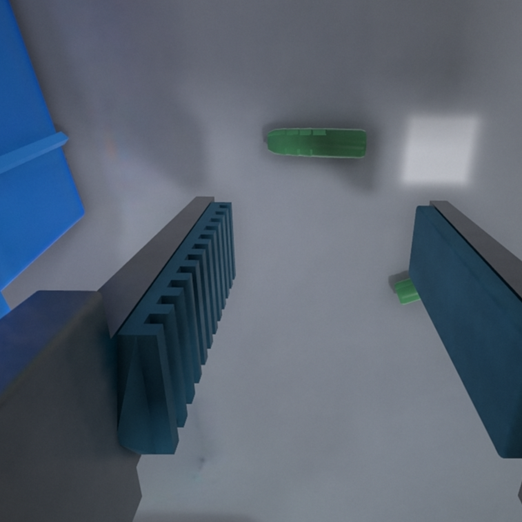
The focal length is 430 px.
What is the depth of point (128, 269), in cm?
5.4
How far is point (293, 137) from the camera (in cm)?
10.3
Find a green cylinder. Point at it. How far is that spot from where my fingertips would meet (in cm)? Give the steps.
Where the fingertips would meet: at (321, 239), depth ≈ 8.9 cm
Green cylinder: at (303, 142), depth ≈ 10.3 cm
Ahead = object depth − fingertip depth = 10.3 − 8.9 = 1.4 cm
Right of the fingertips ≈ -0.4 cm
Down from the fingertips ≈ -2.4 cm
Total distance = √(ahead² + right² + down²) = √(1.4² + (-0.4)² + (-2.4)²) = 2.8 cm
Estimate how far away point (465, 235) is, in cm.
6.9
